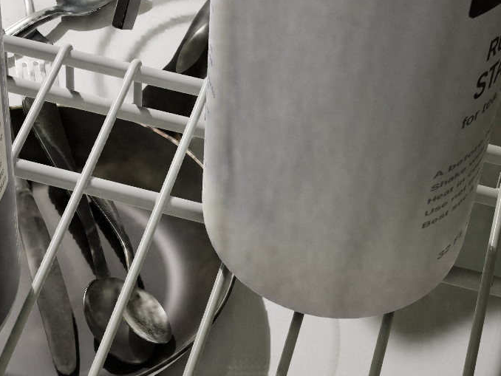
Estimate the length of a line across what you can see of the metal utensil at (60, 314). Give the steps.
Physical size ≈ 1.6 cm
Endpoints: (42, 320), (71, 312)
Apparent size = √((71 − 42)² + (320 − 312)²) = 30 px
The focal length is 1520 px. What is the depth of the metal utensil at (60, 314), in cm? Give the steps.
Distance = focal length × physical size / apparent size = 1520 × 1.6 / 30 = 81.1 cm
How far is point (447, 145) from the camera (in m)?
0.387
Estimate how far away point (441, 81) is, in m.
0.366
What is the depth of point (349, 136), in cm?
37.8
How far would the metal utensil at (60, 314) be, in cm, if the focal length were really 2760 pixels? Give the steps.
Distance = focal length × physical size / apparent size = 2760 × 1.6 / 30 = 147.2 cm
